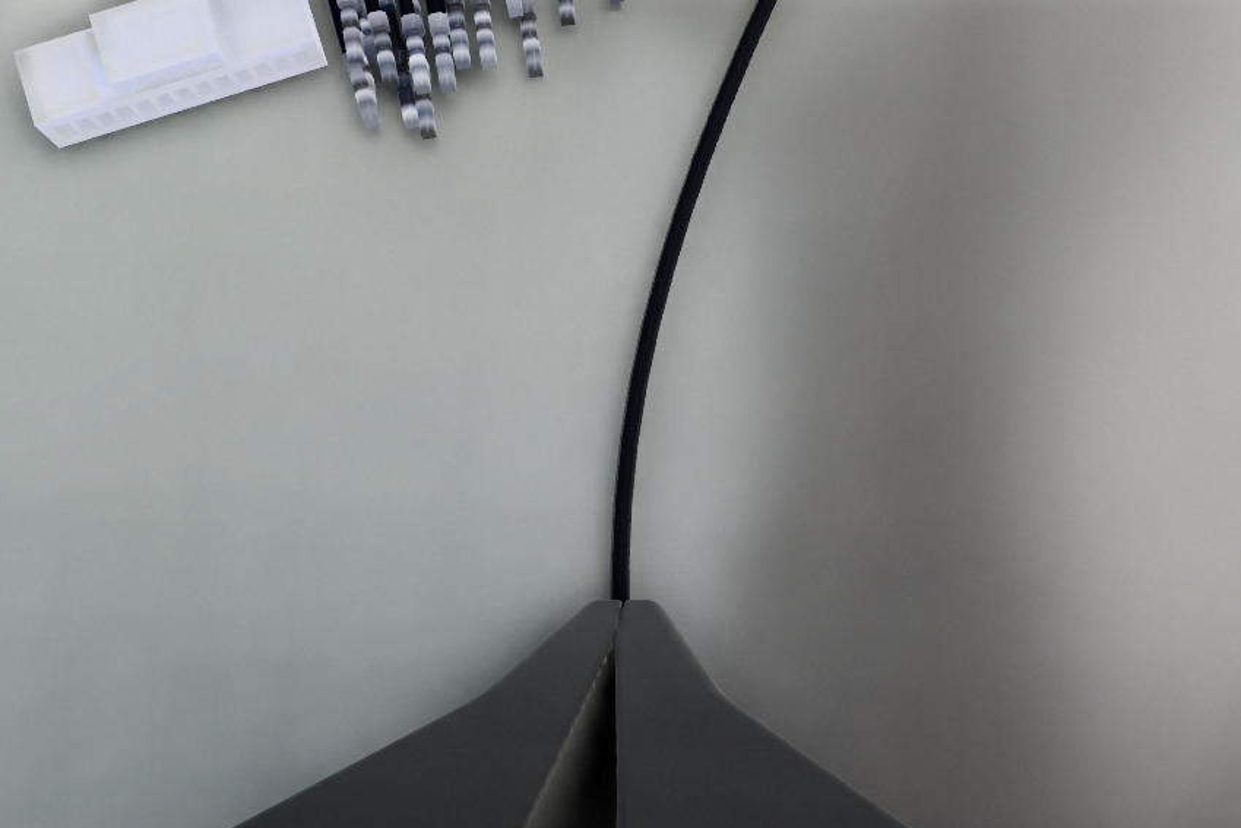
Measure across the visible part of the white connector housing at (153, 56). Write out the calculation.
Actual size ≈ 2.8 cm
Opposite edges: (26, 96), (309, 8)
Size in pixels = √((309 − 26)² + (96 − 8)²) = 296 px
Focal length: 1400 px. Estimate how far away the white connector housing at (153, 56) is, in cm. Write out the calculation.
Depth = focal length × actual size / size in pixels = 1400 × 2.8 / 296 = 13.2 cm
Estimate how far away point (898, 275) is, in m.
0.140
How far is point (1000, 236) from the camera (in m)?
0.140
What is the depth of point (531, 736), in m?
0.085
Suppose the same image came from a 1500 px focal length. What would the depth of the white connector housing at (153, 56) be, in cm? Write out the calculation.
Depth = focal length × actual size / size in pixels = 1500 × 2.8 / 296 = 14.2 cm
